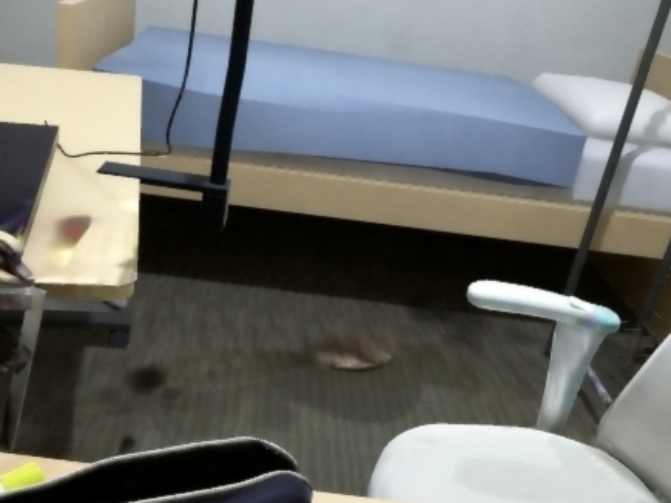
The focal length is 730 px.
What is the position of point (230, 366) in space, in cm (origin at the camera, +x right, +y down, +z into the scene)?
(-29.9, 32.6, 203.7)

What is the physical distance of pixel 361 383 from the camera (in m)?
2.077

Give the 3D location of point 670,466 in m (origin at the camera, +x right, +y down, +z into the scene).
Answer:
(0.477, 0.311, 1.097)

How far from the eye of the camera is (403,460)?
104.4 centimetres

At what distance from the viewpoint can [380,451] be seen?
1809 mm

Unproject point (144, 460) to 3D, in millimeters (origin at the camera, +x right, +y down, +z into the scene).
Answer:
(-93, 101, 342)

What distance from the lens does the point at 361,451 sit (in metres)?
1.796

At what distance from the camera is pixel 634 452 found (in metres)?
1.168

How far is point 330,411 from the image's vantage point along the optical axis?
6.322 feet

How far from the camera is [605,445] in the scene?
1.227 m

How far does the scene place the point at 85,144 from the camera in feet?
4.197

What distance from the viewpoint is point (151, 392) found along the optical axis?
1857 millimetres
